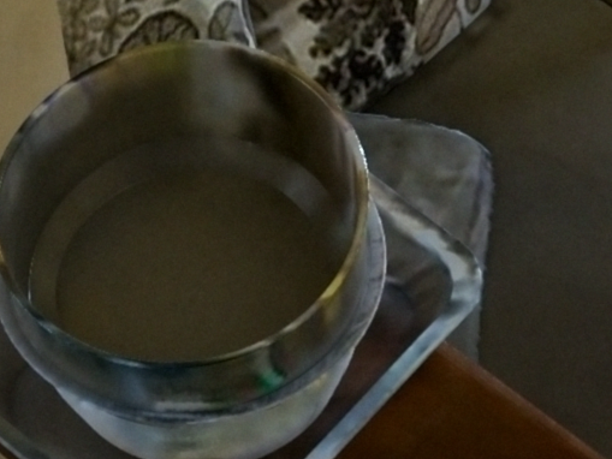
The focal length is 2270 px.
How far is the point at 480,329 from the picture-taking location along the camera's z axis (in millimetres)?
2372

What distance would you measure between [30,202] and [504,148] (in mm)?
1063

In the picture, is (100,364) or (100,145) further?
(100,145)

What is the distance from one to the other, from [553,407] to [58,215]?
0.906 m

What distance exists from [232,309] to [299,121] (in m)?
0.132

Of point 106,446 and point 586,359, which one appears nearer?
point 106,446

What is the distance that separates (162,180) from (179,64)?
3.76 inches

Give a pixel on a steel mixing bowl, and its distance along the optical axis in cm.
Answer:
[189,201], 155.0 cm

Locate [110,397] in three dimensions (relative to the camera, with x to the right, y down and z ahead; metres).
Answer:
(-0.123, 0.106, 1.427)

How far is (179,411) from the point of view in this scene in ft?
4.663

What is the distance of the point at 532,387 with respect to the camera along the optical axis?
2333 mm

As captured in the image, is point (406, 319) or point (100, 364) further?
point (406, 319)

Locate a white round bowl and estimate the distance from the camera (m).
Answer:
(239, 451), 1.503 m

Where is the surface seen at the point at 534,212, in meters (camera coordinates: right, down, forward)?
(0.247, -0.019, 2.449)

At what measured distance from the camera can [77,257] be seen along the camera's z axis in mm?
1533

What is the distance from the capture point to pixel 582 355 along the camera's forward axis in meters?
2.351

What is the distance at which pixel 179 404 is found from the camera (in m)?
1.413

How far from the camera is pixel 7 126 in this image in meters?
1.587

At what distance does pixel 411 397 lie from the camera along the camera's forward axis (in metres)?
1.605
